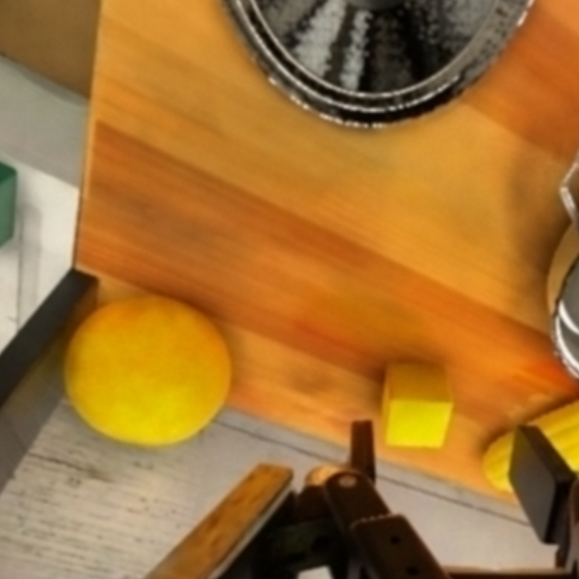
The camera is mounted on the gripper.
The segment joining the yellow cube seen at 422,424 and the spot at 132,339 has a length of 0.129 metres.
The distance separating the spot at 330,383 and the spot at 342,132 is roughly 0.114 metres.
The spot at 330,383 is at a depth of 0.250 metres.
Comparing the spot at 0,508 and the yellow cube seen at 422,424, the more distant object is the yellow cube seen at 422,424.
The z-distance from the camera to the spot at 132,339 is 0.195 metres.
